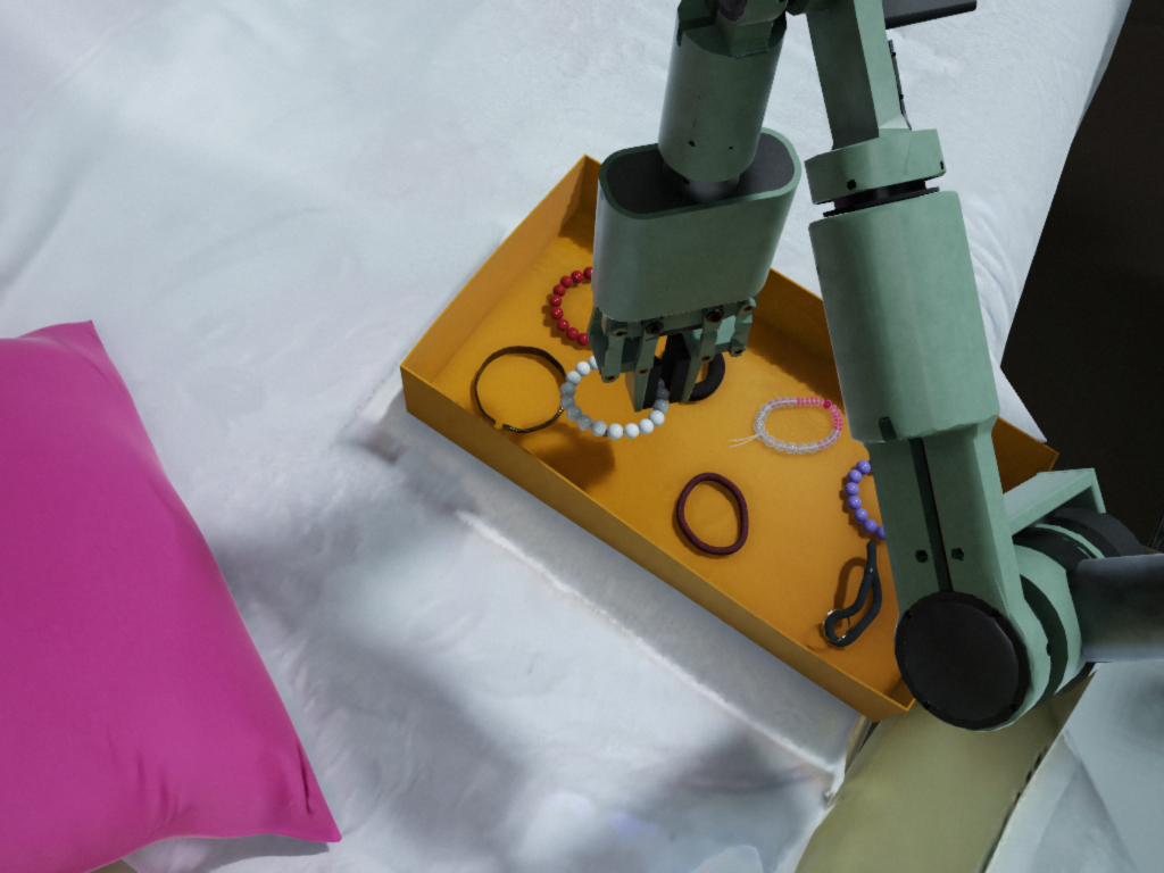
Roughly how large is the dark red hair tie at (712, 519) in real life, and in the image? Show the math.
Physical span ≈ 5.4 cm
Opposite edges: (712, 472), (712, 554)
Span in pixels = 554 - 472 = 82 px
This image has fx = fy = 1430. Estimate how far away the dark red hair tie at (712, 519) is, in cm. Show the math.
Distance = focal length · physical span / span in pixels = 1430 · 5.4 / 82 = 94.2 cm
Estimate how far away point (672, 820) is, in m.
0.845
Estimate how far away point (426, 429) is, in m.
0.944
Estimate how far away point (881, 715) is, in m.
0.853
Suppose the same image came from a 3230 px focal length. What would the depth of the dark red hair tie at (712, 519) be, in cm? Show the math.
Distance = focal length · physical span / span in pixels = 3230 · 5.4 / 82 = 212.7 cm
